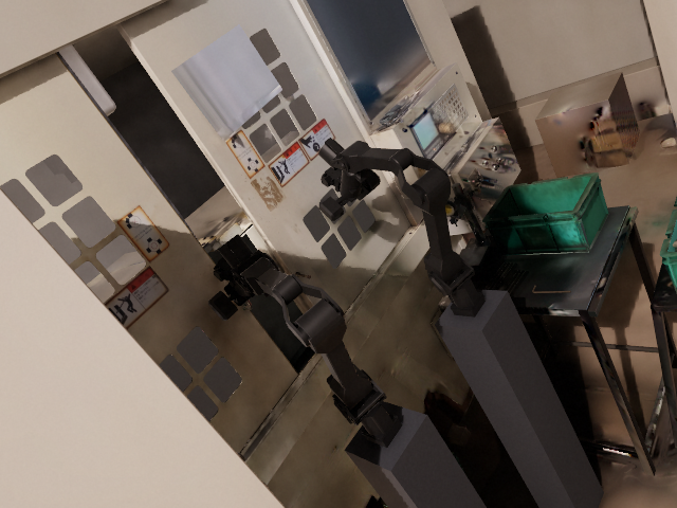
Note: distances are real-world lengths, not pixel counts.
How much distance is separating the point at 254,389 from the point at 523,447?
765 millimetres

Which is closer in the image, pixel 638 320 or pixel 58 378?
pixel 58 378

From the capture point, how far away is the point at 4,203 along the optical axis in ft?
1.648

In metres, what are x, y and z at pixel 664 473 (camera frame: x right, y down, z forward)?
(0.987, 0.664, 1.531)

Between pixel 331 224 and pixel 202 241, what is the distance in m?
0.412

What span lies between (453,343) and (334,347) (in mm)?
512

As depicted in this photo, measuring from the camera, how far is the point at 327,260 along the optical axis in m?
1.523

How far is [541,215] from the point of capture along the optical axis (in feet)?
4.731

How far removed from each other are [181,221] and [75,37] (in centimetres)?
44.2

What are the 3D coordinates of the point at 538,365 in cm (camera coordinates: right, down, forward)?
(53.0, 29.5, 133.3)

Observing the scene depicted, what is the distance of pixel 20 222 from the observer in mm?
511

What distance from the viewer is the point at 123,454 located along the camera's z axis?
0.579 m

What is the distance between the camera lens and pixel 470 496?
3.729ft

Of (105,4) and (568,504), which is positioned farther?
(568,504)

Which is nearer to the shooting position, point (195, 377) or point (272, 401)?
point (195, 377)

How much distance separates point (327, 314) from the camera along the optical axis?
81.3 centimetres

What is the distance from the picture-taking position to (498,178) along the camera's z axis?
190.9cm

